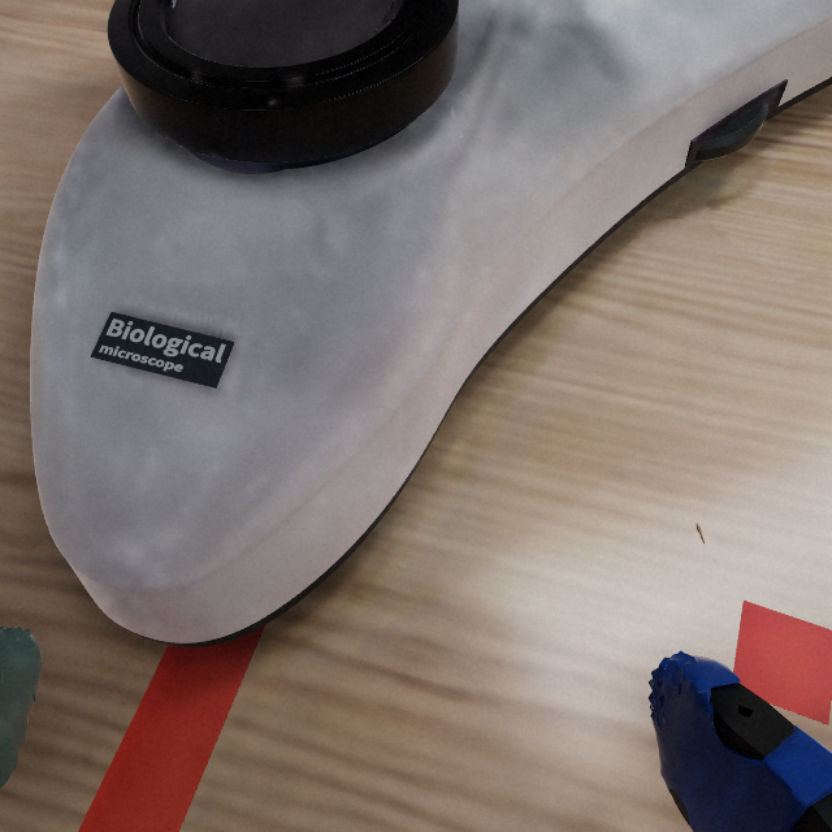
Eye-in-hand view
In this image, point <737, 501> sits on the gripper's right.
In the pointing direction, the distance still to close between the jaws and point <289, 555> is 23 mm.
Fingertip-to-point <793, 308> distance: 159 mm.
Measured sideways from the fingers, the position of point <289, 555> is 11 mm to the left.
